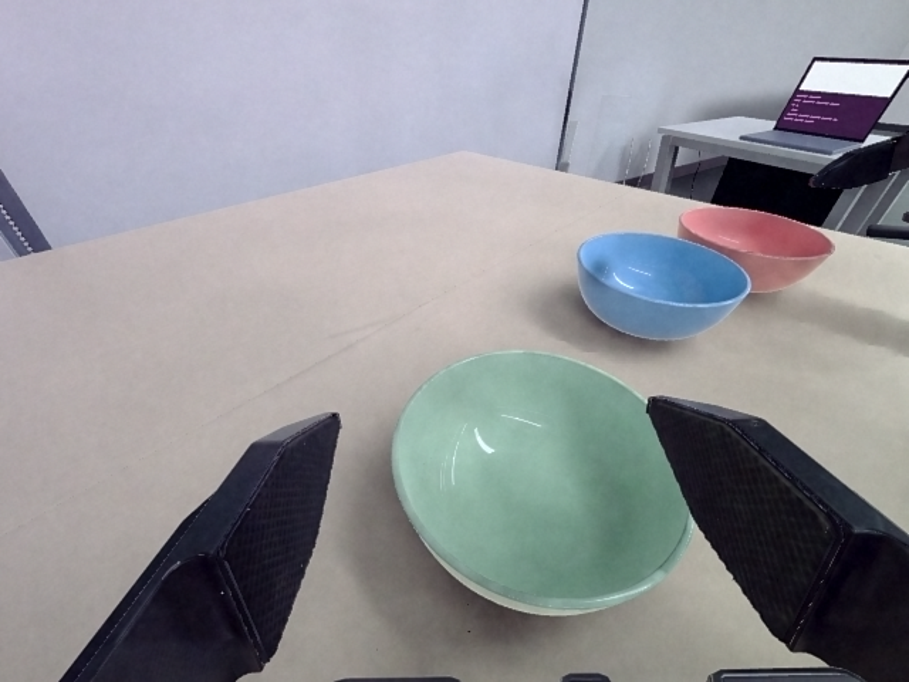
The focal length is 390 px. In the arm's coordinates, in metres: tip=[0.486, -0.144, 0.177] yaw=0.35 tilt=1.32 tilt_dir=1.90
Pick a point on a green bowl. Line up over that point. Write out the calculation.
Green bowl: at (585, 455)
Going straight down, the gripper lands at: (478, 575)
Gap right in the picture ≈ 0.066 m
Gap up in the picture ≈ 0.064 m
Picture right, in the arm's axes = (cos(yaw), sin(yaw)) = (cos(0.35), sin(0.35)) = (0.939, 0.343)
Picture up, in the arm's axes = (-sin(yaw), cos(yaw)) = (-0.343, 0.939)
Move = gap right × picture right + gap up × picture up = 0.066 × (0.939, 0.343) + 0.064 × (-0.343, 0.939) = (0.040, 0.083) m
New position = tip + move = (0.486, -0.144) + (0.040, 0.083) = (0.526, -0.061) m
Distance to move = √(0.040² + 0.083²) = 0.092 m
Lined up already (within 0.02 m)? 0.092 ≥ 0.02, so no
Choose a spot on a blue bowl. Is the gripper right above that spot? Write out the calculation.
Blue bowl: at (662, 306)
Going straight down, the gripper lands at: (478, 575)
Gap right in the picture ≈ 0.139 m
Gap up in the picture ≈ 0.161 m
Picture right, in the arm's axes = (cos(yaw), sin(yaw)) = (cos(0.35), sin(0.35)) = (0.939, 0.343)
Picture up, in the arm's axes = (-sin(yaw), cos(yaw)) = (-0.343, 0.939)
Move = gap right × picture right + gap up × picture up = 0.139 × (0.939, 0.343) + 0.161 × (-0.343, 0.939) = (0.075, 0.199) m
New position = tip + move = (0.486, -0.144) + (0.075, 0.199) = (0.561, 0.055) m
Distance to move = √(0.075² + 0.199²) = 0.213 m
Lined up (within 0.02 m)? 0.213 ≥ 0.02, so no
